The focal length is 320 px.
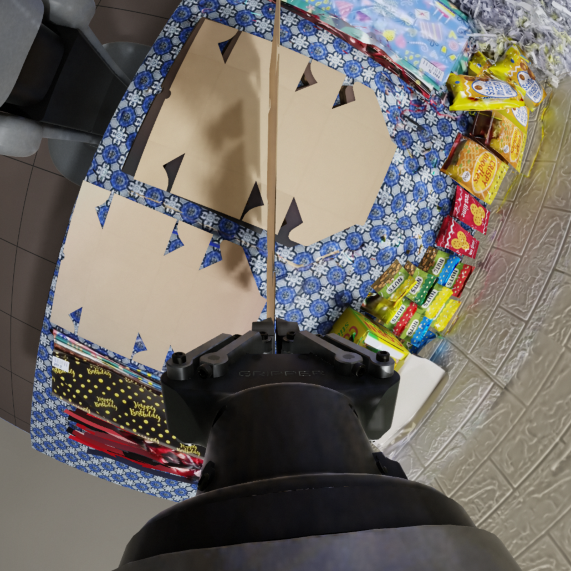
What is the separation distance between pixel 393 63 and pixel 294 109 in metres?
0.220

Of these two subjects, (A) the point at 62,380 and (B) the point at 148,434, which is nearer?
(A) the point at 62,380

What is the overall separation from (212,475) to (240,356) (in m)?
0.075

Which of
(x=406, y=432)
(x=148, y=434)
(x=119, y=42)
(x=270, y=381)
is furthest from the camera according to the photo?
(x=119, y=42)

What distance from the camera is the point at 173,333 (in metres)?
0.622

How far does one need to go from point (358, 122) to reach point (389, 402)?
1.750 feet

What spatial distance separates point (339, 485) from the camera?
0.039 meters

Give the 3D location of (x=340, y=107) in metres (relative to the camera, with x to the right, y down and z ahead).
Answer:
(0.099, -0.311, 0.507)

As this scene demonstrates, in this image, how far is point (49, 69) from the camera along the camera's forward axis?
29.3cm

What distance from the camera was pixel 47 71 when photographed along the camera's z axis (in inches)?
11.56

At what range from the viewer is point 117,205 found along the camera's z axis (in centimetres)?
52.7

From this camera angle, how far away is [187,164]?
50.6 cm

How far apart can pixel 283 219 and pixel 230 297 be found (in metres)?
0.181

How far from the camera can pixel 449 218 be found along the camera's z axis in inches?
23.43

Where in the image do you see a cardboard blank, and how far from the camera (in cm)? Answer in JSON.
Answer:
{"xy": [205, 102], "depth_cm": 47.5}

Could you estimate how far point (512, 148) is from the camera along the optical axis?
1.635 ft

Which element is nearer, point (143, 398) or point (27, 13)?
point (27, 13)

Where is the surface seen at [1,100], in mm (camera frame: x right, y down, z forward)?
(-337, -214, 232)
